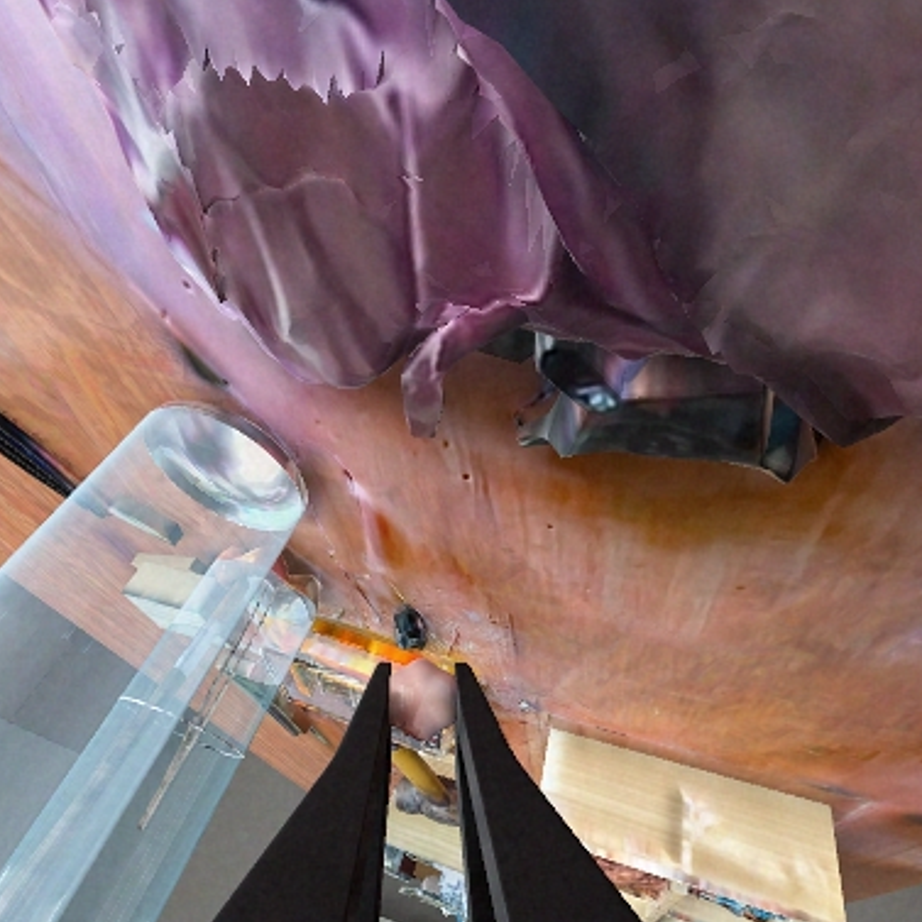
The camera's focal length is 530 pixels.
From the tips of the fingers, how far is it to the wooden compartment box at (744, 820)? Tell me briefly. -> About 9.5 inches from the wooden compartment box at (744, 820).
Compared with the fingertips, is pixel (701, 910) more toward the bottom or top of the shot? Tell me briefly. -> Pixel (701, 910) is closer to the bottom edge than the fingertips.
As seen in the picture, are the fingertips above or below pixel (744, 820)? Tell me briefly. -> In the picture, the fingertips are above pixel (744, 820).
